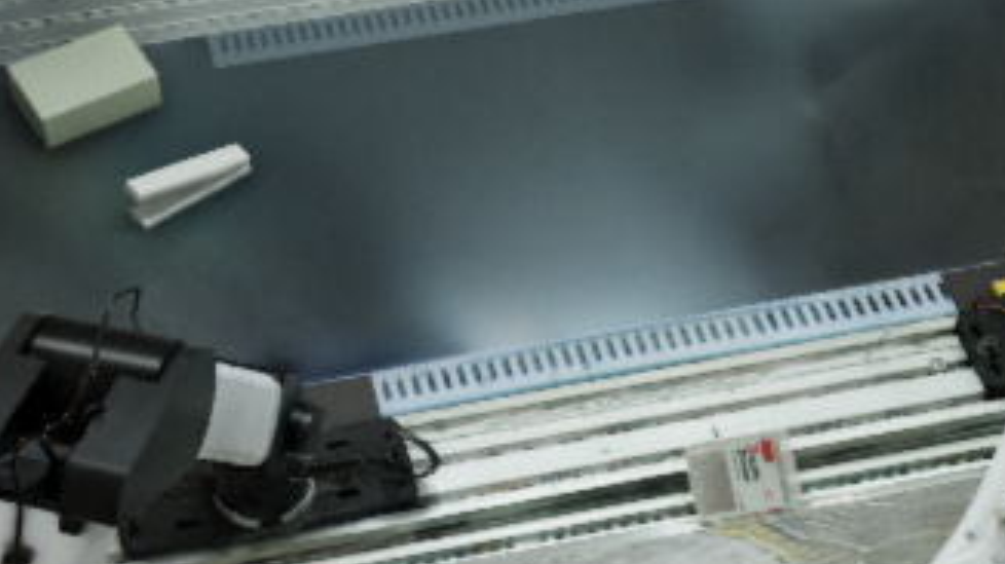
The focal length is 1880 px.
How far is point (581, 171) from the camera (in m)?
1.453
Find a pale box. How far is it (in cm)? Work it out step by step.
Location: (81, 84)
Edges: (22, 109), (147, 61)
Apparent span = sqrt((147 - 22)**2 + (109 - 61)**2) = 134 px
True span ~ 10.5 cm
Depth = focal length * true span / apparent span = 1880 * 10.5 / 134 = 147.3 cm
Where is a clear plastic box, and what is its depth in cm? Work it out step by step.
Location: (759, 460)
Edges: (691, 484), (795, 465)
Apparent span = sqrt((795 - 691)**2 + (484 - 465)**2) = 106 px
True span ~ 7.2 cm
Depth = focal length * true span / apparent span = 1880 * 7.2 / 106 = 127.7 cm
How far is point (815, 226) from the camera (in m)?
1.417
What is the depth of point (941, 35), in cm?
154.7
